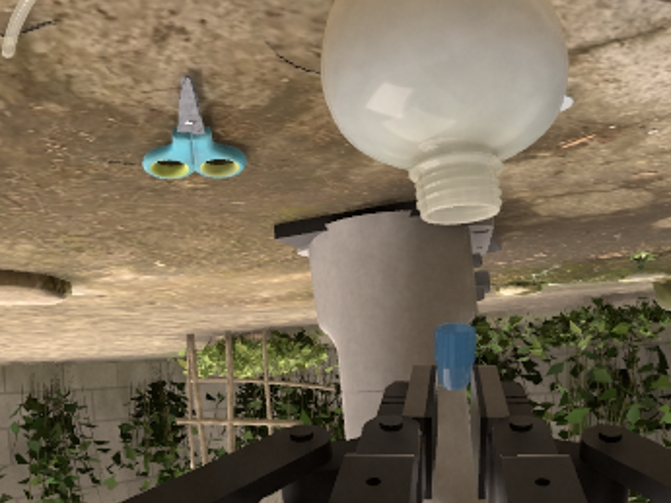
Operator: i need the depth for the point at 374,303
Measure in m. Format: JSON
Robot: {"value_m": 0.450}
Operator: Depth estimate for the point at 362,185, please. Measure in m. Format: JSON
Robot: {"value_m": 0.411}
Operator: what is distance of the flat loose stone at 49,288 to the camera
Measure in m. Format: JSON
Robot: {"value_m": 0.586}
Operator: From the camera's point of view, is the white plastic bottle at 409,88 or the point at 148,105 farther away? Format: JSON
Robot: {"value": "point at 148,105"}
Operator: Length of the straight line joining the white plastic bottle at 409,88 and the flat loose stone at 49,288? Measure in m. Format: JSON
Robot: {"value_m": 0.561}
Operator: how far is it the point at 362,185 to the point at 148,105
Measure in m. Format: JSON
Robot: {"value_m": 0.186}
Operator: How far do you reckon the point at 374,303 is from the point at 162,494? Measure in m. Format: JSON
Robot: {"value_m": 0.364}
